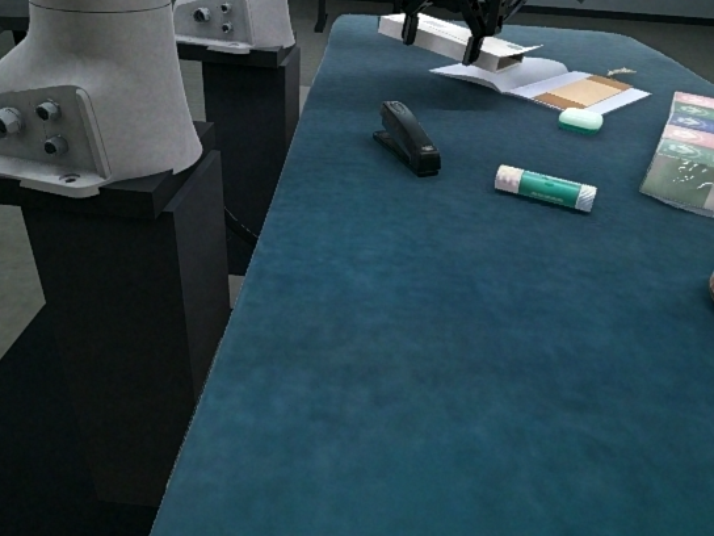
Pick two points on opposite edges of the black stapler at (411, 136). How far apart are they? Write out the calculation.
Real size ≈ 4.6 cm
Endpoints: (393, 157), (421, 125)
Size in pixels = √((421 - 393)² + (157 - 125)²) = 43 px
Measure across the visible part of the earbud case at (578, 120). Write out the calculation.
Real size ≈ 5.3 cm
Endpoints: (559, 115), (600, 126)
Size in pixels = √((600 - 559)² + (126 - 115)²) = 42 px
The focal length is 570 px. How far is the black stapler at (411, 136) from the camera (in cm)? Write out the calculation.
Depth = focal length · real size / size in pixels = 570 · 4.6 / 43 = 61.0 cm
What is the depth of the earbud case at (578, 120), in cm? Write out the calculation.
Depth = focal length · real size / size in pixels = 570 · 5.3 / 42 = 71.9 cm
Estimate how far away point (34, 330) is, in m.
1.24
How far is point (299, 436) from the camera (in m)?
0.30
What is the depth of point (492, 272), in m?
0.45
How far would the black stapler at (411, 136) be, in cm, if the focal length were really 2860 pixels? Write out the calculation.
Depth = focal length · real size / size in pixels = 2860 · 4.6 / 43 = 306.0 cm
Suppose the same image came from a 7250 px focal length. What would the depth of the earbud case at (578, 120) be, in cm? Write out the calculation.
Depth = focal length · real size / size in pixels = 7250 · 5.3 / 42 = 914.9 cm
